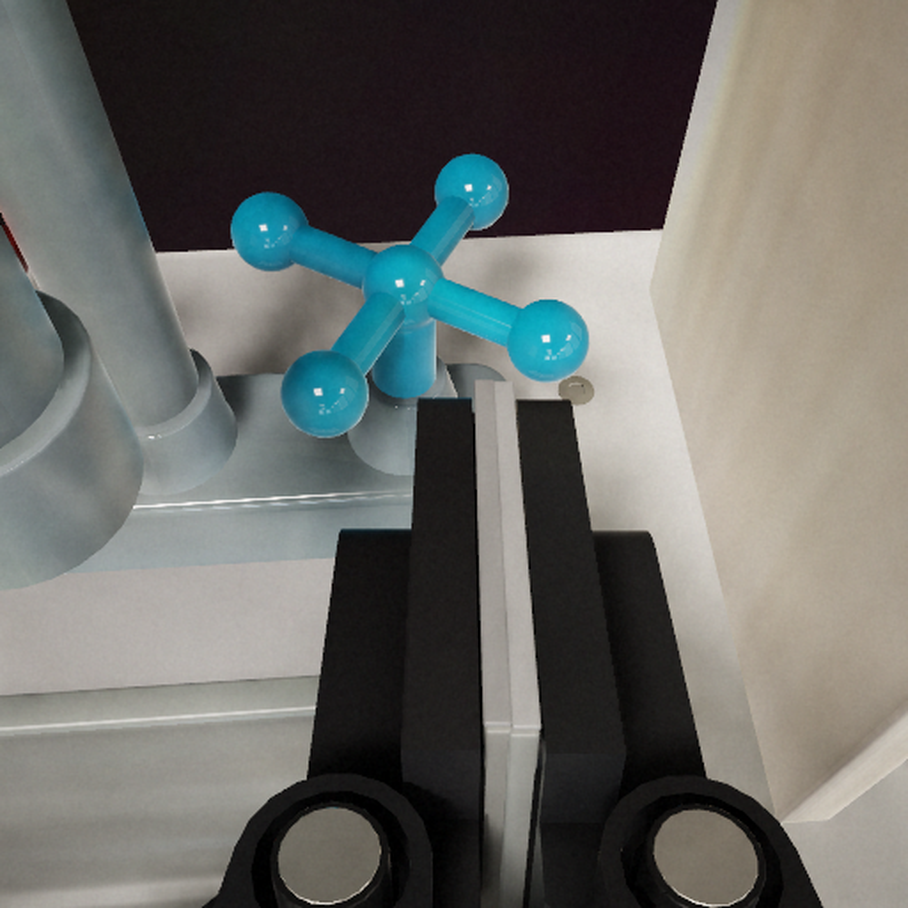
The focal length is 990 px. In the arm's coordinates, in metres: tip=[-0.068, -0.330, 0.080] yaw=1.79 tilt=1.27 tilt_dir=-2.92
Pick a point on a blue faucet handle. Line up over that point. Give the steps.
Blue faucet handle: pixel (259, 222)
Going straight down, the gripper lands at: (469, 814)
Error right in the image ≈ -0.033 m
Error up in the image ≈ 0.062 m
Image right, in the arm's axes = (cos(yaw), sin(yaw)) = (cos(1.79), sin(1.79)) = (-0.217, 0.976)
Image up, in the arm's axes = (-sin(yaw), cos(yaw)) = (-0.976, -0.217)
Move = error right · image right + error up · image up = -0.033 · (-0.217, 0.976) + 0.062 · (-0.976, -0.217) = (-0.053, -0.046) m
Goal = tip + move = (-0.068, -0.330) + (-0.053, -0.046) = (-0.121, -0.376) m
Distance to move = √((-0.053)² + (-0.046)²) = 0.070 m
Already lined up (within 0.02 m)? 0.070 ≥ 0.02, so no
